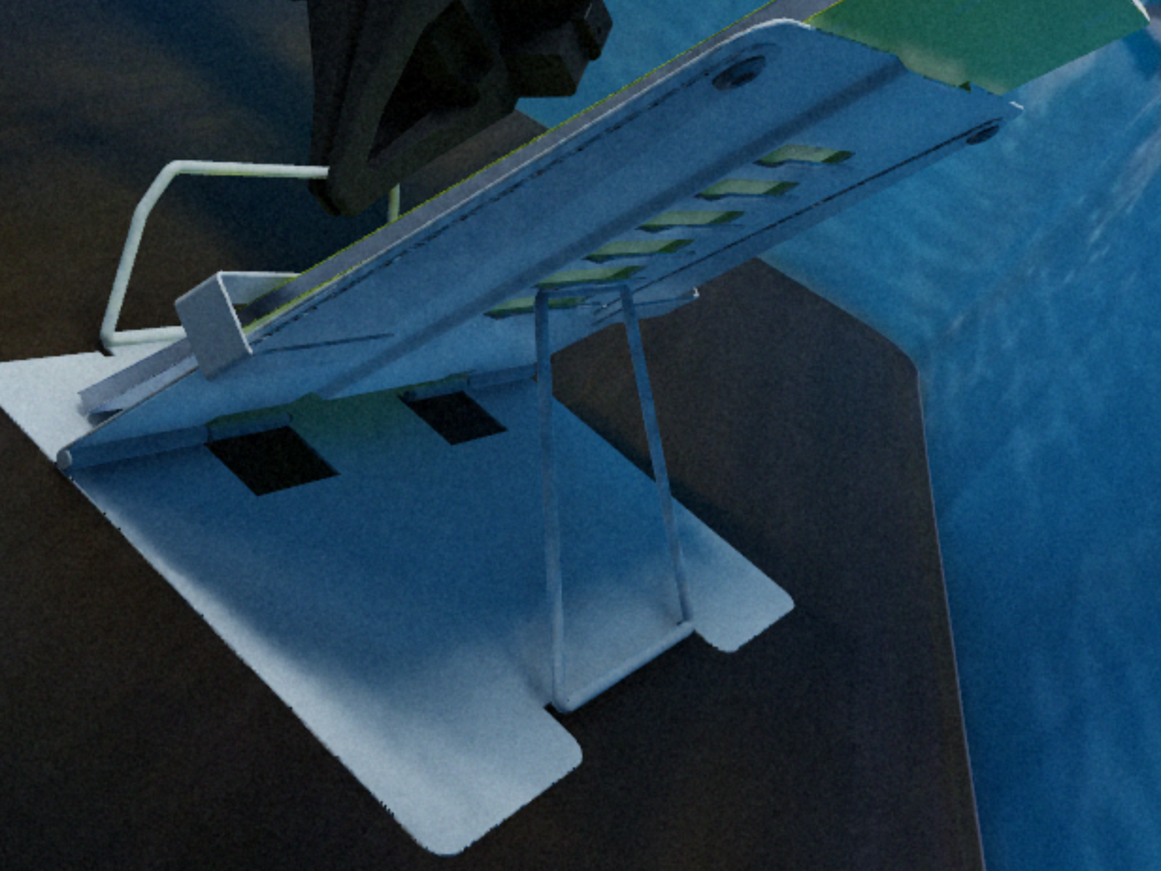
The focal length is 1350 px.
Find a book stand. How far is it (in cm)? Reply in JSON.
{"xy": [347, 604], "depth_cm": 31.9}
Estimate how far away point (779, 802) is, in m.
0.344
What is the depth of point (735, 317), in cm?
68.4
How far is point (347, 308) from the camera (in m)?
0.278
